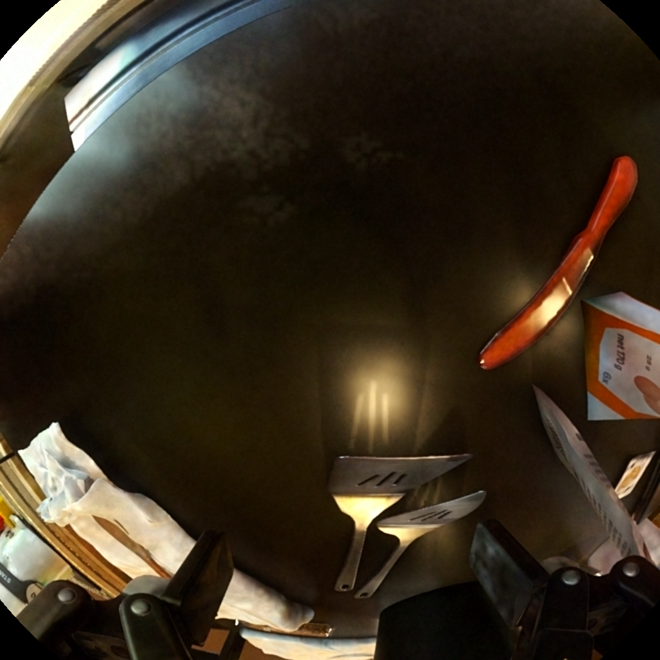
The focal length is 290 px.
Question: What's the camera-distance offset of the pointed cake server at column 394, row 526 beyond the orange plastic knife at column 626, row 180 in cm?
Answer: Roughly 9.3 cm.

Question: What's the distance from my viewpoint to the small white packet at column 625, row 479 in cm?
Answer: Estimated at 18.6 cm.

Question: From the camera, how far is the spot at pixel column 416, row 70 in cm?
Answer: Maybe 9.5 cm.

